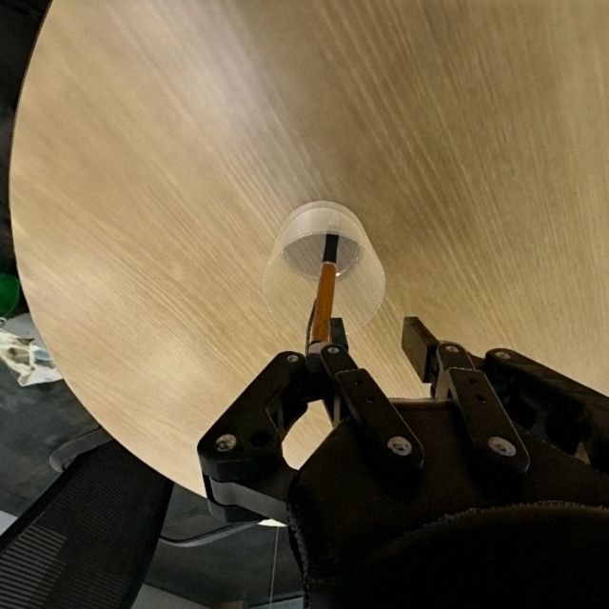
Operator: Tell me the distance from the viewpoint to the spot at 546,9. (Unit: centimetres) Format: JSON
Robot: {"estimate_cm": 17.7}
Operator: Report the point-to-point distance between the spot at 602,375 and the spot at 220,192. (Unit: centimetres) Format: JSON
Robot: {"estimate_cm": 47.6}
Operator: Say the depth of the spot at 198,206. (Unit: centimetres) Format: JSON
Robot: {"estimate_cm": 24.8}
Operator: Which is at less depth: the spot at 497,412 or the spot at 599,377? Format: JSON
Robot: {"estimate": "spot at 497,412"}
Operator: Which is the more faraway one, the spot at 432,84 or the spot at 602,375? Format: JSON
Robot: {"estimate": "spot at 602,375"}
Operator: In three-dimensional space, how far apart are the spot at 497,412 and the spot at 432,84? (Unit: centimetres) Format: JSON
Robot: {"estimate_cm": 22.2}
